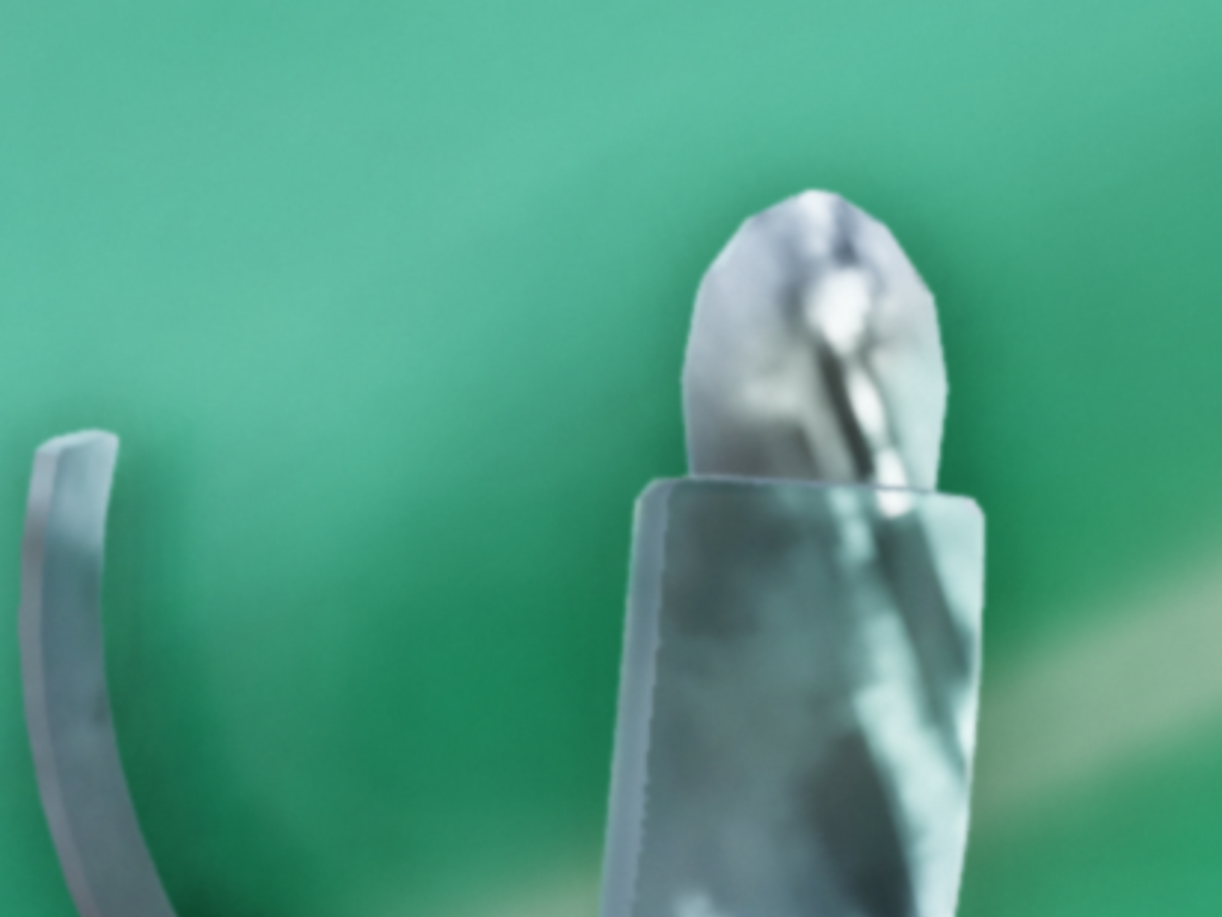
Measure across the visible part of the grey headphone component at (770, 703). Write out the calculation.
Real span: about 2.8 cm
Edge pixels: (620, 690), (975, 722)
Apparent span = sqrt((975 - 620)^2 + (722 - 690)^2) = 356 px
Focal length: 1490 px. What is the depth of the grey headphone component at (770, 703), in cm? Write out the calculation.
Distance = focal length * real span / apparent span = 1490 * 2.8 / 356 = 11.7 cm
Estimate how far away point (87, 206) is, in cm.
14.0
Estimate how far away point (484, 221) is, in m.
0.141
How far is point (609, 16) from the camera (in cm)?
13.6
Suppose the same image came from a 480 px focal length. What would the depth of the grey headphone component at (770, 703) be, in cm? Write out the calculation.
Distance = focal length * real span / apparent span = 480 * 2.8 / 356 = 3.8 cm
